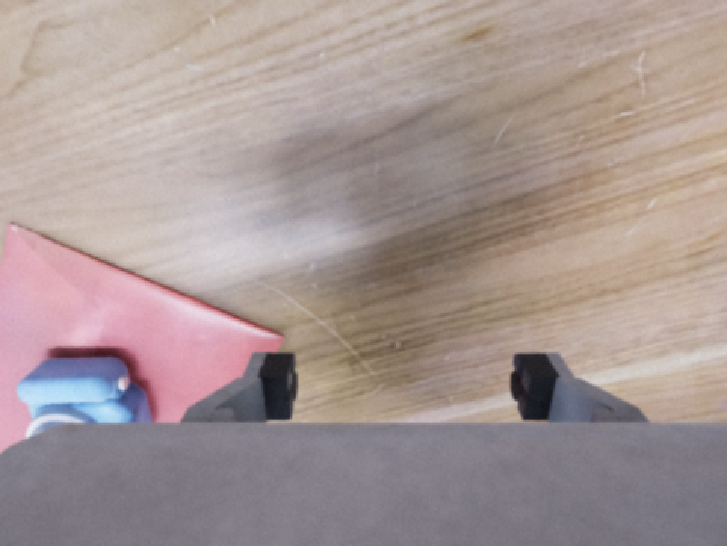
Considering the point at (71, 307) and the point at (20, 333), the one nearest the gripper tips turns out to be the point at (71, 307).
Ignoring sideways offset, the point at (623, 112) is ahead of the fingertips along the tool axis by 115 mm.
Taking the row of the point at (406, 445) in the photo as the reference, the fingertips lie above it.
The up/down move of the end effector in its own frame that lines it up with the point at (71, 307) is 25 mm down.
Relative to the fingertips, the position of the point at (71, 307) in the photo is higher.
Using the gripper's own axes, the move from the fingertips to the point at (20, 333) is 221 mm to the left, 42 mm down and 96 mm forward.
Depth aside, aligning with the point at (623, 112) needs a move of 119 mm to the right and 79 mm up.
